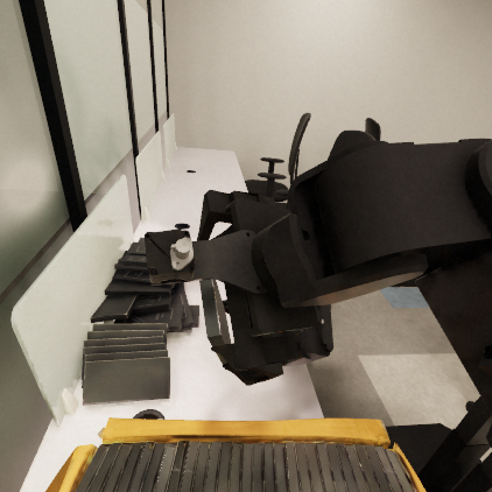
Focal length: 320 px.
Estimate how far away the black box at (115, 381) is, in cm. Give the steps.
Physical span ~ 18.4 cm
Edges: (84, 383), (169, 378)
Span in pixels = sqrt((169 - 84)**2 + (383 - 378)**2) = 85 px
Distance from the camera = focal length * physical span / span in pixels = 320 * 18.4 / 85 = 69.3 cm
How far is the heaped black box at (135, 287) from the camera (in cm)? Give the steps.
Physical span ~ 15.6 cm
Edges: (106, 287), (160, 287)
Span in pixels = 160 - 106 = 54 px
Distance from the camera = focal length * physical span / span in pixels = 320 * 15.6 / 54 = 92.4 cm
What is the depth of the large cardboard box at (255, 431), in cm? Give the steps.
Physical span ~ 41.4 cm
Edges: (101, 429), (387, 433)
Span in pixels = sqrt((387 - 101)**2 + (433 - 429)**2) = 286 px
Distance from the camera = focal length * physical span / span in pixels = 320 * 41.4 / 286 = 46.3 cm
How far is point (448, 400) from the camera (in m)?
1.689
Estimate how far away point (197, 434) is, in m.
0.443
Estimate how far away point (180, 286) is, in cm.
100.3
